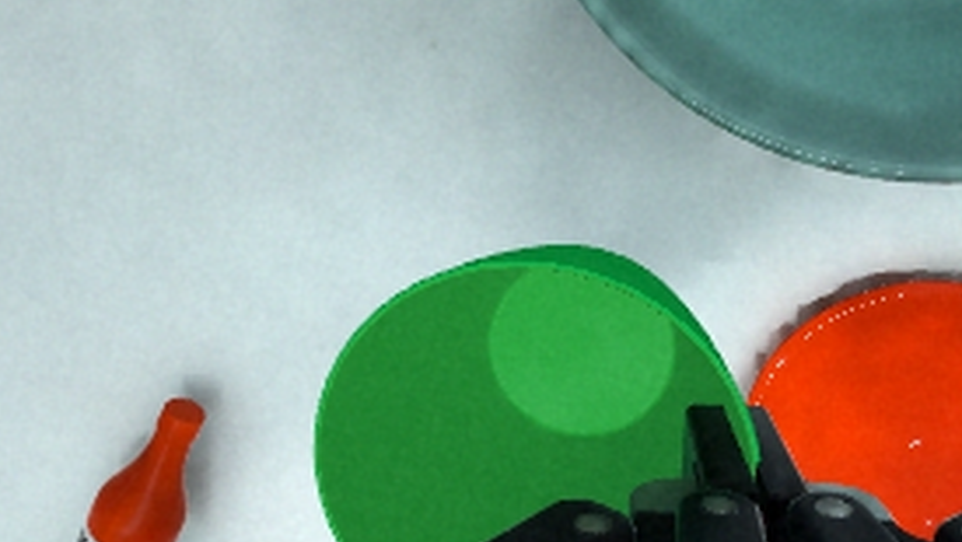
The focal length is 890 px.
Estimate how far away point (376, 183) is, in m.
0.27
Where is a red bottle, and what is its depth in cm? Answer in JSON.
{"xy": [124, 512], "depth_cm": 30.7}
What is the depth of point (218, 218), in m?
0.29
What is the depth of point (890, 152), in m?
0.16
